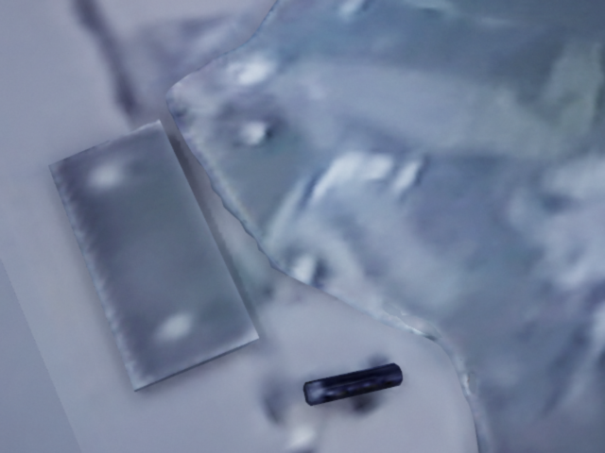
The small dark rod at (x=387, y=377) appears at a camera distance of 0.158 m.
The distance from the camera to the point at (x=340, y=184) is 0.175 m.
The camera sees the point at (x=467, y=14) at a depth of 0.201 m.
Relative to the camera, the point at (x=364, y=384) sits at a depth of 0.156 m.
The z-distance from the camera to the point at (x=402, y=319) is 0.168 m.
